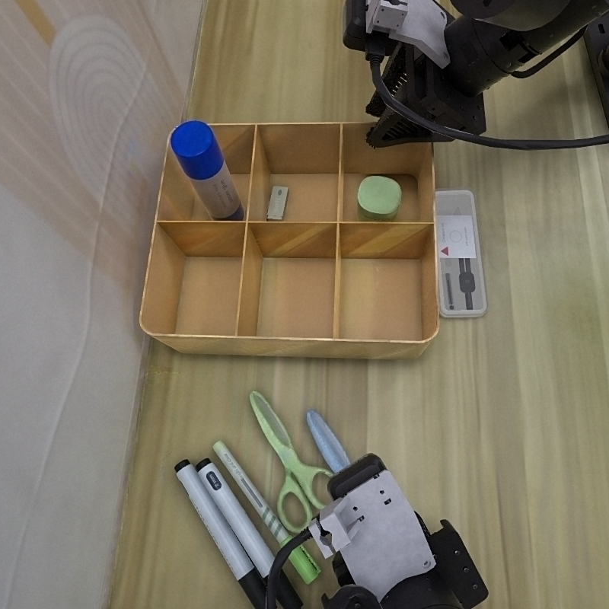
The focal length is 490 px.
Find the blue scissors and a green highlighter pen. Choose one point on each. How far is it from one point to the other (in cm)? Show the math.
Blue scissors: pixel (317, 424), depth ≈ 45.1 cm
Green highlighter pen: pixel (278, 527), depth ≈ 42.0 cm
Offset in the image plane ≈ 8.8 cm
Depth offset = 45.1 − 42.0 = 3.1 cm
Total distance = √(offset in the image plane² + depth offset²) = √(8.8² + 3.1²) = 9.3 cm
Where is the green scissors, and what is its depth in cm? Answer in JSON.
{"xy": [302, 474], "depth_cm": 43.5}
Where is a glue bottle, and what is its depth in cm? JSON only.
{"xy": [220, 186], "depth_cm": 45.1}
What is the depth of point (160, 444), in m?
0.462
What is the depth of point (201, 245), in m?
0.491
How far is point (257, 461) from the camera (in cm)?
45.0
